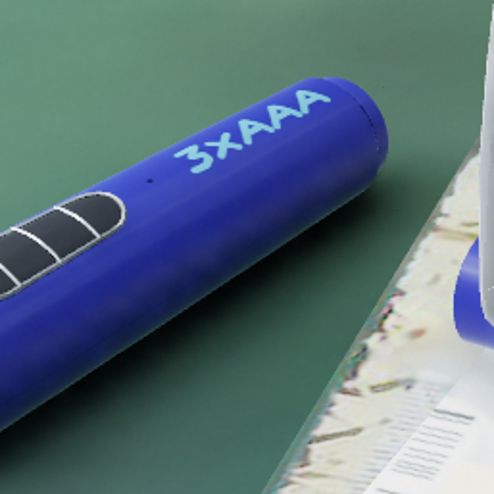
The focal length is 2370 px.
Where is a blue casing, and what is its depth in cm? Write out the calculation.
Pixel: (191, 235)
Edges: (33, 215), (121, 351)
Span in pixels = √((121 − 33)² + (351 − 215)²) = 162 px
Physical span ≈ 3.7 cm
Distance = focal length × physical span ÷ span in pixels = 2370 × 3.7 ÷ 162 = 54.1 cm
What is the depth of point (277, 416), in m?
0.531
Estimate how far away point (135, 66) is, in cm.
69.1
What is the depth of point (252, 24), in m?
0.700
